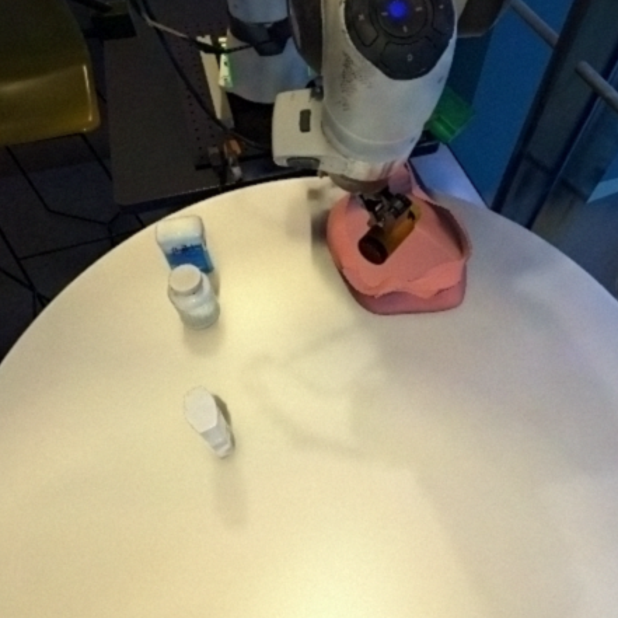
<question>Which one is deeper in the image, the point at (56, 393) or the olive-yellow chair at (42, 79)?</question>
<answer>the olive-yellow chair at (42, 79)</answer>
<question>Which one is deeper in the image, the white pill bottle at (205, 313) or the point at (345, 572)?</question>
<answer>the white pill bottle at (205, 313)</answer>
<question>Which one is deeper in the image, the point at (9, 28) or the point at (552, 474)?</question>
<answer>the point at (9, 28)</answer>
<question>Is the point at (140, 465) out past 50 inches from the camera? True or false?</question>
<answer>false</answer>
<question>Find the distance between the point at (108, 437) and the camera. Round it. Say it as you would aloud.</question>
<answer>twenty-four inches</answer>
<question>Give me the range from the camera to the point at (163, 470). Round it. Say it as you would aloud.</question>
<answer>twenty-four inches</answer>
